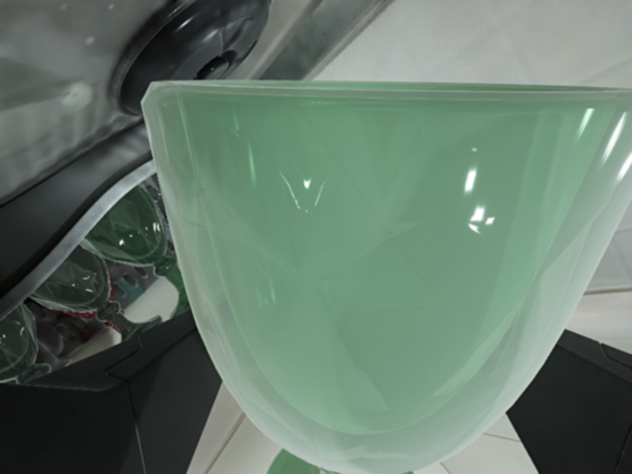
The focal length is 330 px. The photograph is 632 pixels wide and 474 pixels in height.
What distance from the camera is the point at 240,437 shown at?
58.1 centimetres

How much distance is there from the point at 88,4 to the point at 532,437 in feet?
0.71

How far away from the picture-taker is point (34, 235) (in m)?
0.25

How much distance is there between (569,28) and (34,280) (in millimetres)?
422

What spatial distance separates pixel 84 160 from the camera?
273 millimetres

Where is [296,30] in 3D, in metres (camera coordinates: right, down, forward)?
(-0.018, -0.196, 0.316)

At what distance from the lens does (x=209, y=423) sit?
55.5cm

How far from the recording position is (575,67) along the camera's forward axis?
248mm

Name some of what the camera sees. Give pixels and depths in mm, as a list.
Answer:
- light green goblet (370, 291): 36 mm

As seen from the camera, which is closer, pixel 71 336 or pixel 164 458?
pixel 164 458

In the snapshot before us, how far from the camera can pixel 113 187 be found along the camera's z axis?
0.27m

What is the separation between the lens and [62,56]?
0.16m

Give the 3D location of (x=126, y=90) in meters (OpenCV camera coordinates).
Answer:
(-0.122, -0.095, 0.214)

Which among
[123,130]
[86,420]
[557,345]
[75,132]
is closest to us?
[86,420]

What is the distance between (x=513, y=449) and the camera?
64.4 cm

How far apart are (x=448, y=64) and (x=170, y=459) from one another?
1.086 feet

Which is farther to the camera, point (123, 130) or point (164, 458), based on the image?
point (123, 130)

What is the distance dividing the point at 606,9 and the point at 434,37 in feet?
0.37
